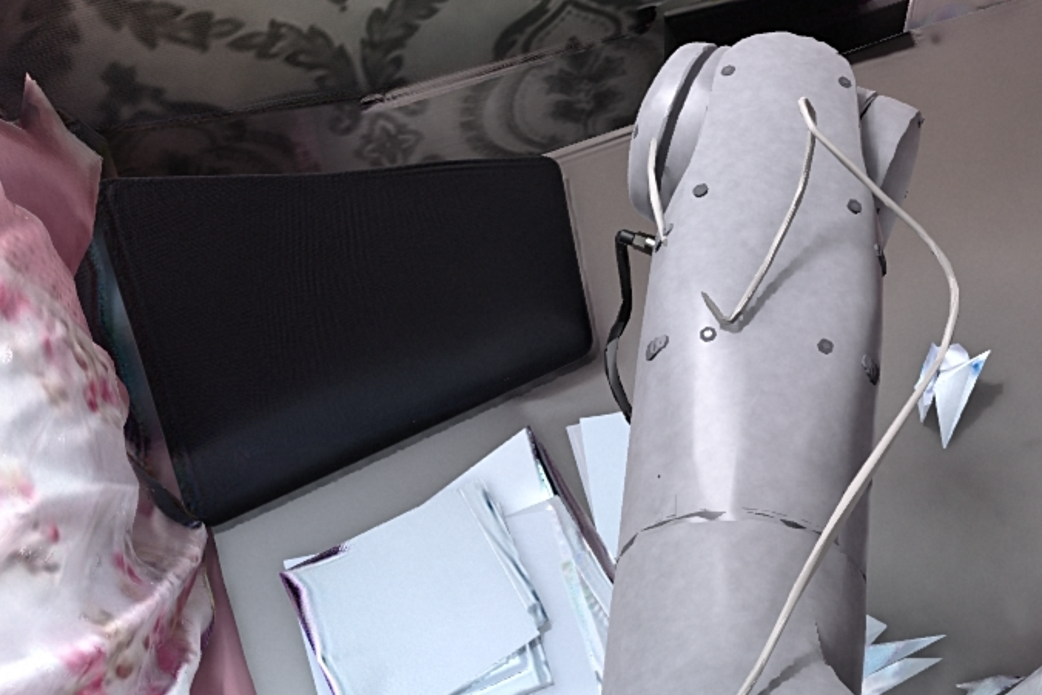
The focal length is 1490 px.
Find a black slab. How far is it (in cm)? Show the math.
Position in the image: (262, 318)
Edge pixels: (140, 358), (571, 229)
Size in the image = sqrt((571 - 140)^2 + (358 - 229)^2) = 450 px
Physical size ≈ 31.2 cm
Depth = focal length * physical size / size in the image = 1490 * 31.2 / 450 = 103.3 cm
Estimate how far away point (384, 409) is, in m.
1.006
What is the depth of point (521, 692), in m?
0.937
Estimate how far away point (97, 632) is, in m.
0.797
